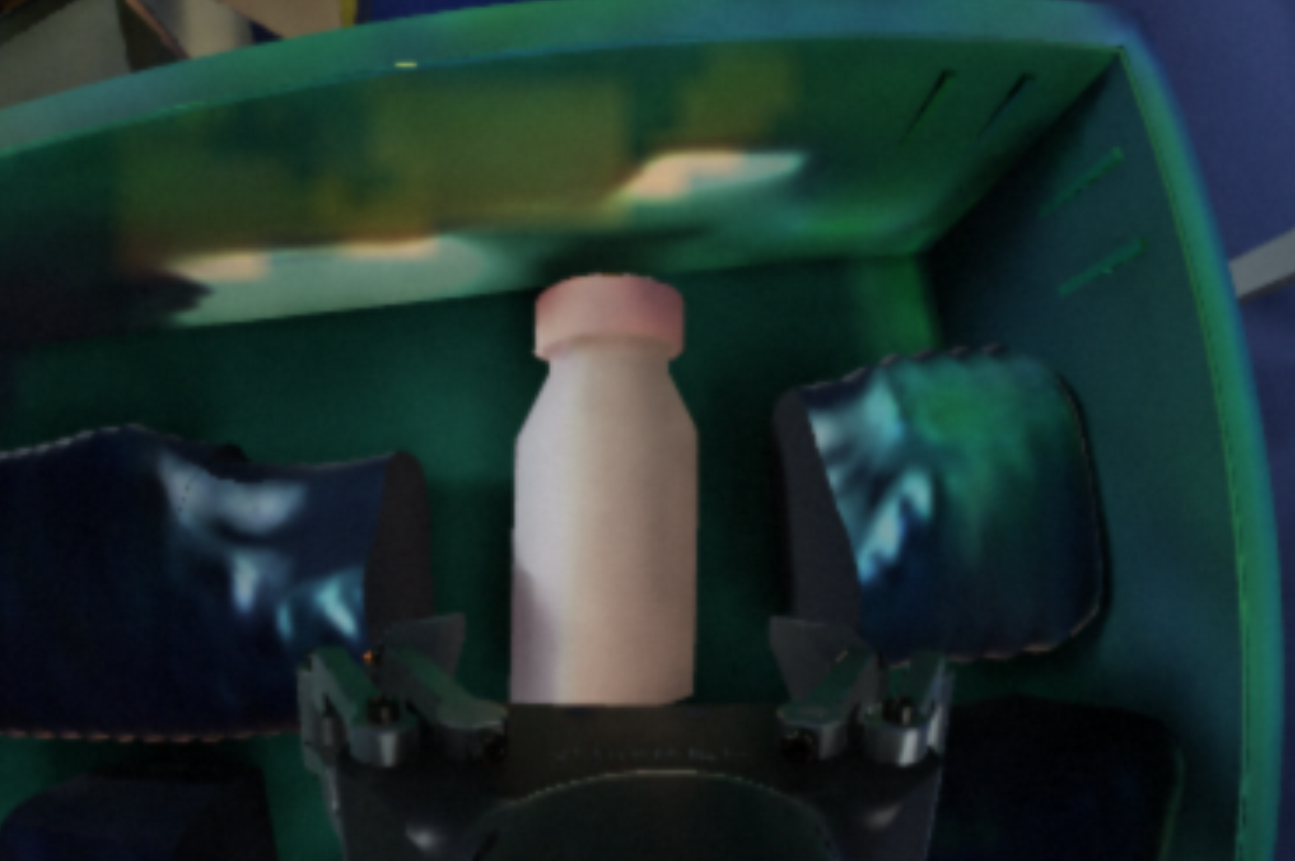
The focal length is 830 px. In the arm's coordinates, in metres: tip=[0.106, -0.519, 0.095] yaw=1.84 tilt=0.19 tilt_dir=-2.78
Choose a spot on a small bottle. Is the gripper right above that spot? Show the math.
Small bottle: pixel (603, 481)
Spot straight below the gripper: (614, 606)
Offset right in the picture ≈ -0.004 m
Offset up in the picture ≈ 0.044 m
Picture right, in the arm's axes = (cos(yaw), sin(yaw)) = (cos(1.84), sin(1.84)) = (-0.266, 0.964)
Picture up, in the arm's axes = (-sin(yaw), cos(yaw)) = (-0.964, -0.266)
Move = offset right · picture right + offset up · picture up = -0.004 · (-0.266, 0.964) + 0.044 · (-0.964, -0.266) = (-0.041, -0.016) m
Target = tip + move = (0.106, -0.519) + (-0.041, -0.016) = (0.065, -0.535) m
Distance to move = √((-0.041)² + (-0.016)²) = 0.044 m
Lined up (within 0.02 m)? 0.044 ≥ 0.02, so no
